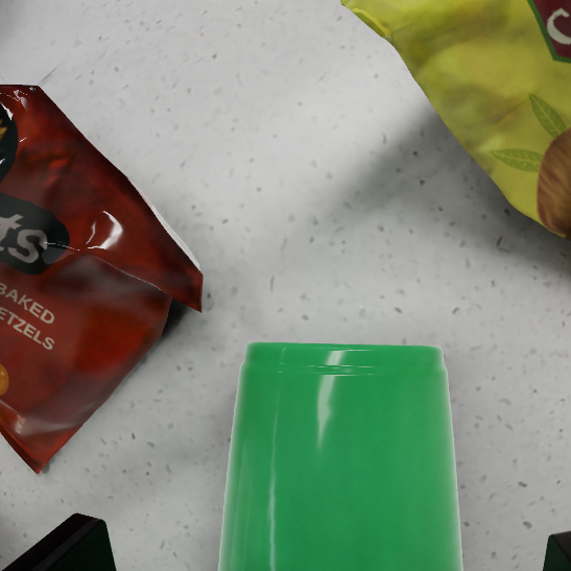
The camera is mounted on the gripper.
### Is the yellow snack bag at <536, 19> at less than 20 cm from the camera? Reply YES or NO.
YES

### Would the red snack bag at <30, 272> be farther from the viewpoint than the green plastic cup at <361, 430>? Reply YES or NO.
YES

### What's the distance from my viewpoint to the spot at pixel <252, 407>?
Depth: 11.4 cm.

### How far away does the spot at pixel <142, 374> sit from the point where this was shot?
Estimated at 17.5 cm.

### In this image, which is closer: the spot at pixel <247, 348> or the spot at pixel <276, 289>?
The spot at pixel <247, 348>, it seems.

